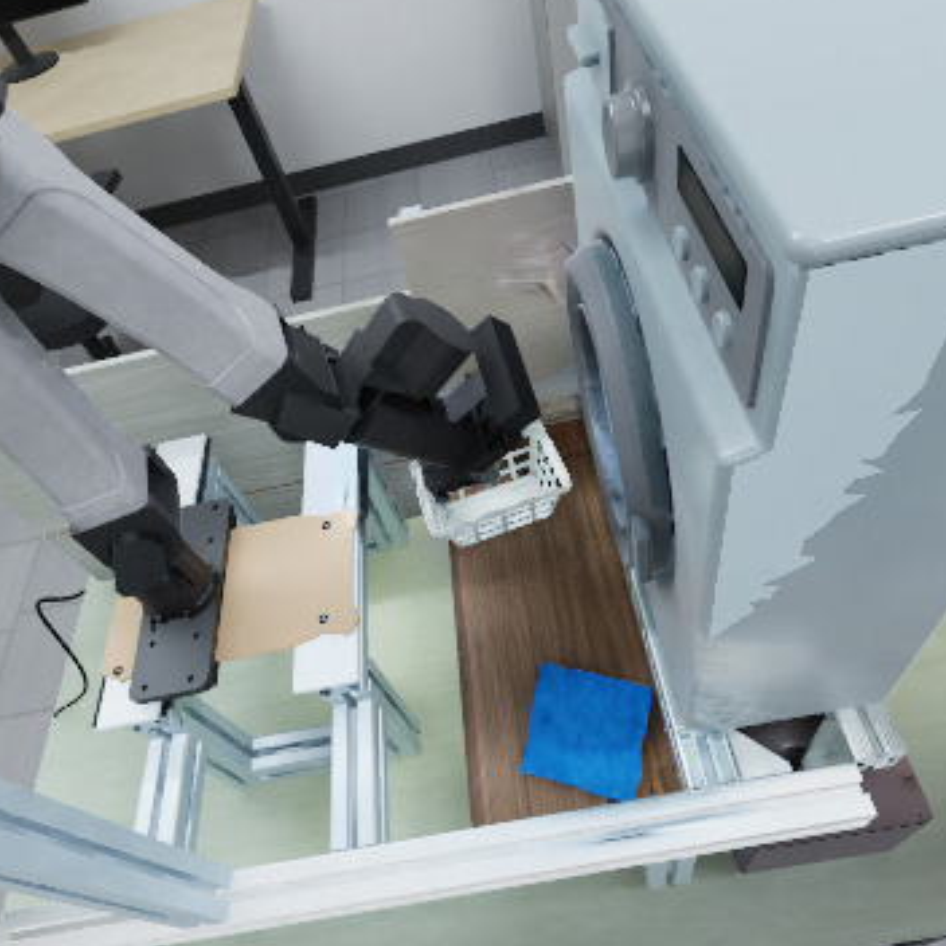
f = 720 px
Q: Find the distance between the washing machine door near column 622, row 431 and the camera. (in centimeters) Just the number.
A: 43
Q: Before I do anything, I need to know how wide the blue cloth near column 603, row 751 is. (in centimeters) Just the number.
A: 10
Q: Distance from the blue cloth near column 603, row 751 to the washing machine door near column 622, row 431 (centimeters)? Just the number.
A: 31
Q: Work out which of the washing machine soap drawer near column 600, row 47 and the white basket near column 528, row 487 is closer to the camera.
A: washing machine soap drawer
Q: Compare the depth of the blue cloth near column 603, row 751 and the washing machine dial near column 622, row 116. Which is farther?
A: blue cloth
